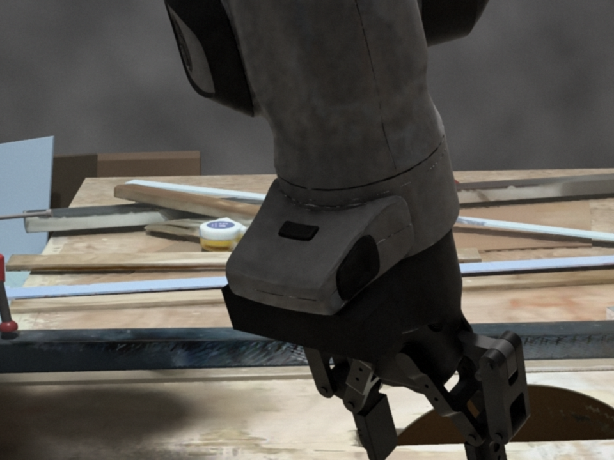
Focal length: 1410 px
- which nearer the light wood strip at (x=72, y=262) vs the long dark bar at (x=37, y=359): The long dark bar.
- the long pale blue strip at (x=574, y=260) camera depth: 1.69 m.
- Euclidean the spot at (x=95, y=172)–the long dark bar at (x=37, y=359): 1.05 m.
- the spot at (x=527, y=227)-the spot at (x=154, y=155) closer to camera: The spot at (x=527, y=227).
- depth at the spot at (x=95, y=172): 2.40 m.
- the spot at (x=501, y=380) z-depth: 0.73 m.
